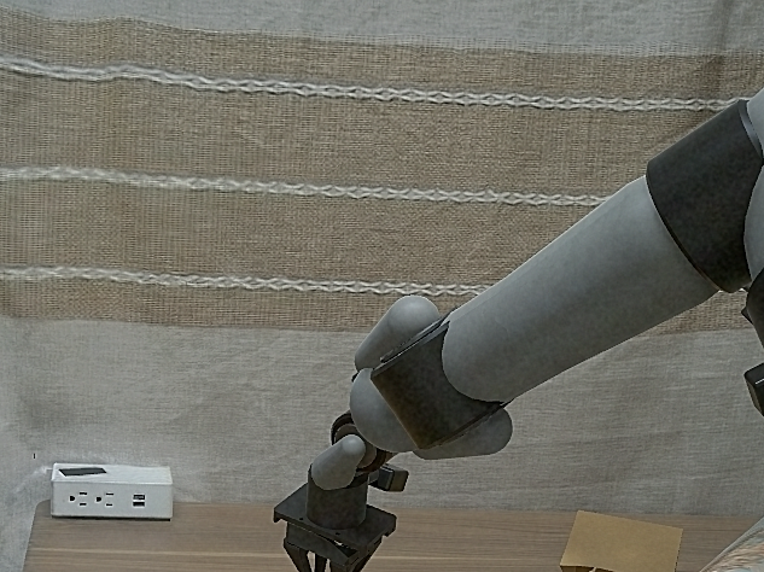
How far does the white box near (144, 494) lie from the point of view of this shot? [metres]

~1.53 metres.

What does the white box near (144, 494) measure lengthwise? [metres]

~0.14 metres.

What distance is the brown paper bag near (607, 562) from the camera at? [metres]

~1.38 metres.

